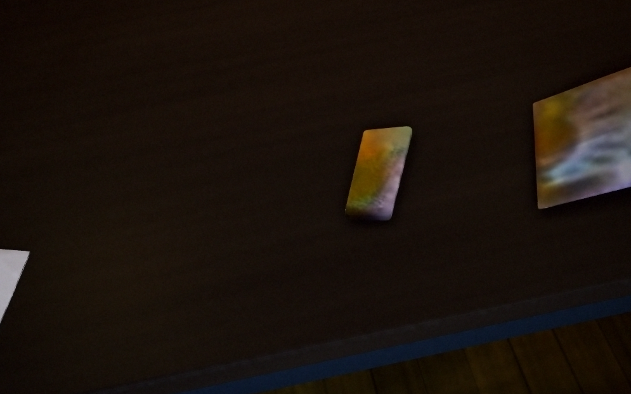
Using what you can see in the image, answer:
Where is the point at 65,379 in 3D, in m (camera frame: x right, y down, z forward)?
(-0.148, 0.108, 0.421)

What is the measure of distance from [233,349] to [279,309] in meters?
0.039

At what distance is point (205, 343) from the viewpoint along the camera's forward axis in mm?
434

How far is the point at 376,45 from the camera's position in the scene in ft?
2.008

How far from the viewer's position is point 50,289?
0.462 metres

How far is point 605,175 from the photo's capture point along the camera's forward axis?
19.19 inches

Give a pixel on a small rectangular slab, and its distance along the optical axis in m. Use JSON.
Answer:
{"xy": [368, 196], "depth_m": 0.494}

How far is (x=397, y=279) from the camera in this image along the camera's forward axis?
18.04 inches

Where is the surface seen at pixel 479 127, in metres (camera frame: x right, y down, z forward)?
(0.126, -0.053, 0.544)

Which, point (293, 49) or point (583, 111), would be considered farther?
point (293, 49)

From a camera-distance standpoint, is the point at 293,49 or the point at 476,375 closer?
the point at 293,49

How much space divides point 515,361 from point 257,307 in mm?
885

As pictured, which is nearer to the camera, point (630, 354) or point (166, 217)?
point (166, 217)

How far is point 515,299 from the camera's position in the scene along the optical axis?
0.446 meters

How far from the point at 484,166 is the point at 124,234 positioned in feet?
0.856

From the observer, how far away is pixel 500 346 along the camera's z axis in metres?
1.239

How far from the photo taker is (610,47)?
601 millimetres

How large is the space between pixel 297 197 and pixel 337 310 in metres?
0.096
